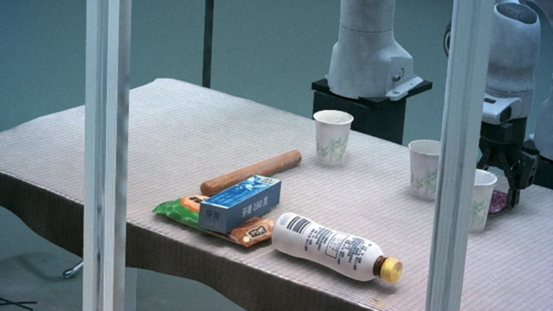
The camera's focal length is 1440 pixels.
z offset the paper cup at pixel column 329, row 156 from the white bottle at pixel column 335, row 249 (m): 0.44
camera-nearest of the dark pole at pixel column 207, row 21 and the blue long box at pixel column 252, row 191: blue long box
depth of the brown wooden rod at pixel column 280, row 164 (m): 2.56
